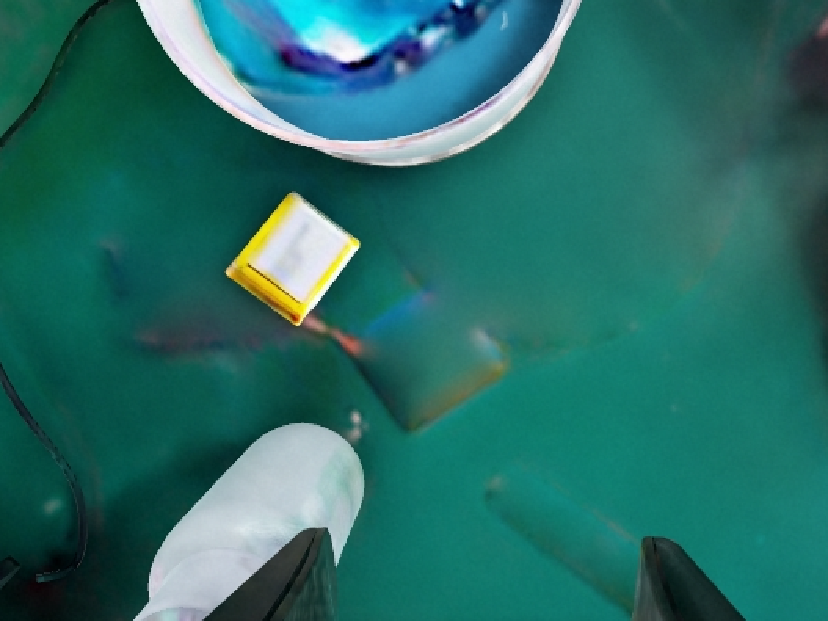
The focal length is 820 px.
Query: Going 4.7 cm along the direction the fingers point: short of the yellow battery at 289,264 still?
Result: Yes.
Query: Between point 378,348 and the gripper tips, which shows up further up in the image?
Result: Point 378,348.
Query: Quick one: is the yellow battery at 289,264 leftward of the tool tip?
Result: Yes.
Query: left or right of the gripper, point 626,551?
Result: Right.
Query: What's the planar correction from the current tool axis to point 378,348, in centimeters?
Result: 3 cm left, then 4 cm down.
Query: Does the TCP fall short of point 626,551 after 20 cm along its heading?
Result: No.
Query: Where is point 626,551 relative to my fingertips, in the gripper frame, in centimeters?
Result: 4 cm right, then 9 cm down, then 10 cm forward.
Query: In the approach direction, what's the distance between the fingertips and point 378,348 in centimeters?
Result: 12 cm.
